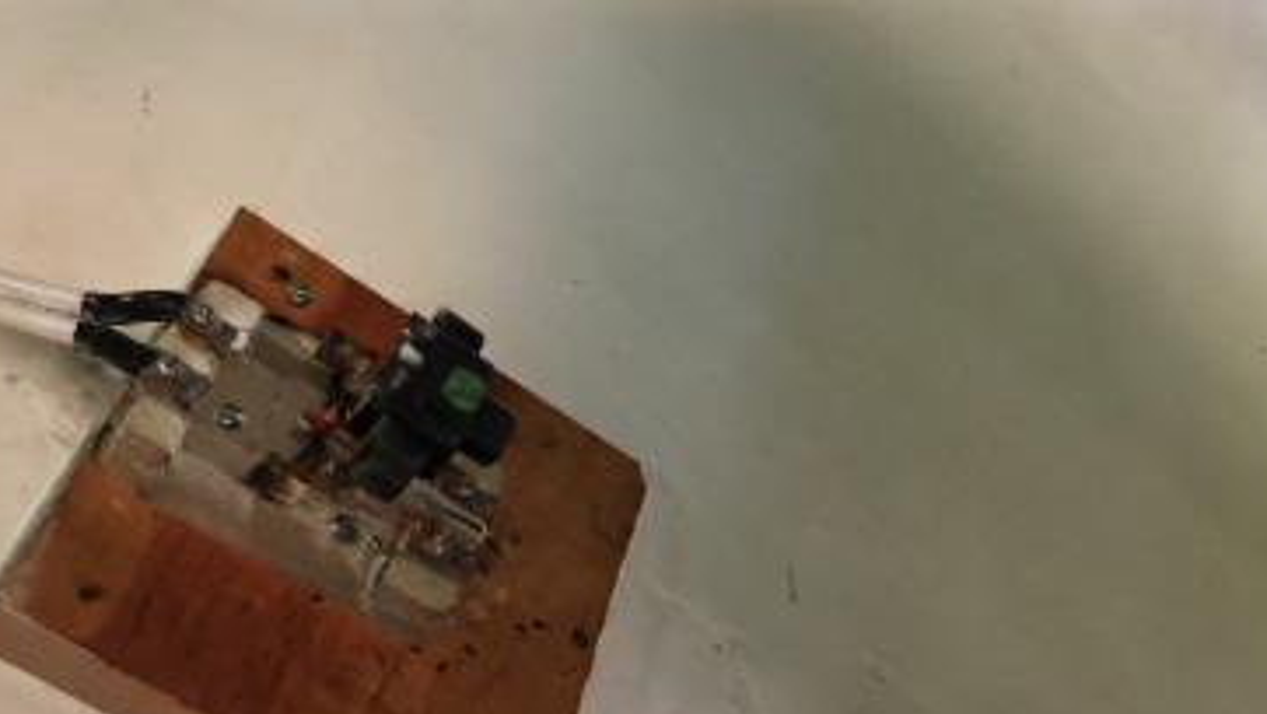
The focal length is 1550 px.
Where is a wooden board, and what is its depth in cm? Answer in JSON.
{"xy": [442, 645], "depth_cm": 36.0}
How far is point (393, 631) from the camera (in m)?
0.35
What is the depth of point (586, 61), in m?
0.54
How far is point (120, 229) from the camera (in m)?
0.39
